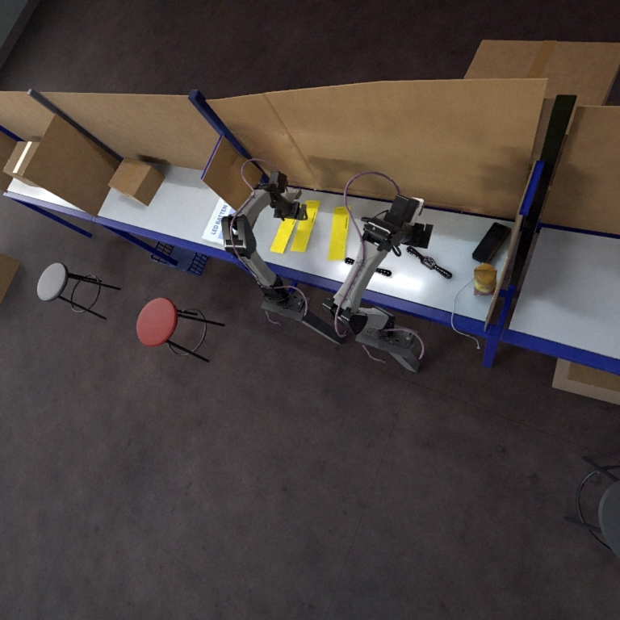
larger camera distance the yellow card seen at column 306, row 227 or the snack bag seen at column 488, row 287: the yellow card
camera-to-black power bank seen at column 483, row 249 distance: 1.32 m
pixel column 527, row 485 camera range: 1.72 m
